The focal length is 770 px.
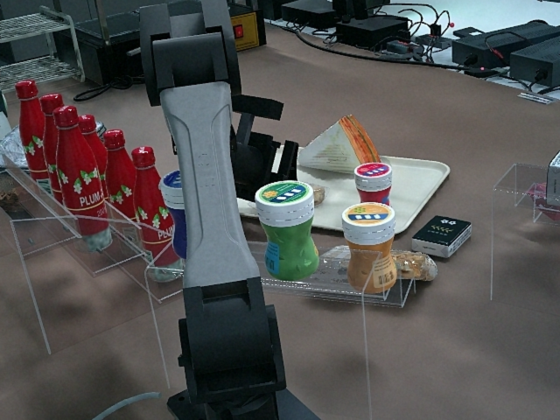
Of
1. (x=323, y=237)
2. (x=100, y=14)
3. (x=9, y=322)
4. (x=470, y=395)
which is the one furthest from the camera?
(x=100, y=14)

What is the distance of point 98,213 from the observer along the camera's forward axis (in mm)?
963

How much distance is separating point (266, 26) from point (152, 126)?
853mm

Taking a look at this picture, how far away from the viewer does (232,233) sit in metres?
0.661

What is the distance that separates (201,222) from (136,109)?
1156 mm

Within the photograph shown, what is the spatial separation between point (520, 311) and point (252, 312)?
414 mm

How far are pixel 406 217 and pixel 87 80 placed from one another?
46.97 inches

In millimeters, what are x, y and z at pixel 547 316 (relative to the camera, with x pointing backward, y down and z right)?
(-892, 124, 311)

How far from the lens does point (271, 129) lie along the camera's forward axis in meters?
1.548

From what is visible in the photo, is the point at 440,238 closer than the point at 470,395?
No

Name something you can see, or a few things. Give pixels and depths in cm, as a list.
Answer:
- wrapped sandwich (325, 150): 130.1 cm
- wire rack (34, 26): 197.2 cm

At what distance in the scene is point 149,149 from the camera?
3.216ft

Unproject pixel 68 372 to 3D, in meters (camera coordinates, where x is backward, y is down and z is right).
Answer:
(-0.894, 0.189, -0.246)

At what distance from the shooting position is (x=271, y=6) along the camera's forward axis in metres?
2.466

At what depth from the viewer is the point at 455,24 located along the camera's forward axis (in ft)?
7.236

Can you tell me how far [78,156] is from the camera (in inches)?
36.52

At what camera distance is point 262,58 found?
2049 mm

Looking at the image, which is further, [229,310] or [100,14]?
[100,14]
